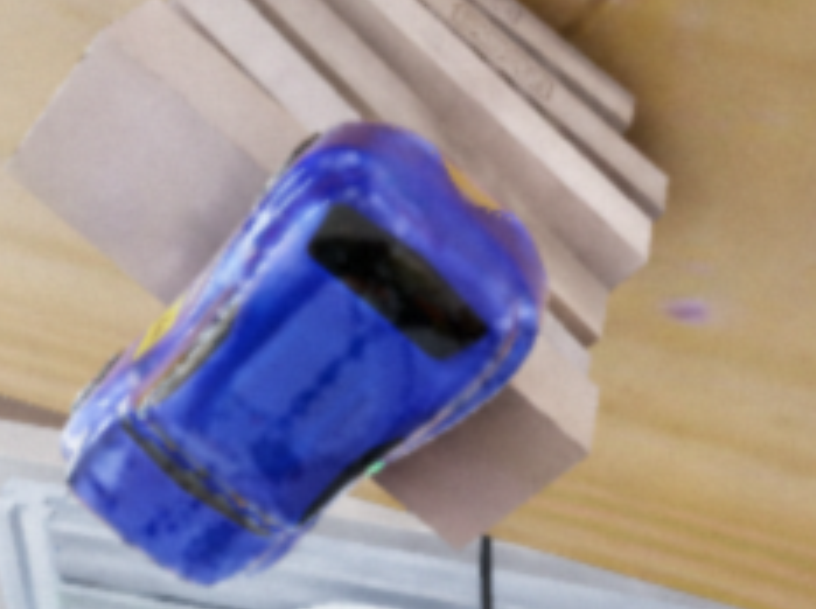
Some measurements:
<question>Work out whether the wooden block @ (621, 155) or the blue toy car is the more distant one. Tell me briefly.</question>
<answer>The more distant is the wooden block.</answer>
<question>Width of the blue toy car please. Tell me briefly.</question>
<answer>Somewhere near 0.030 m.</answer>
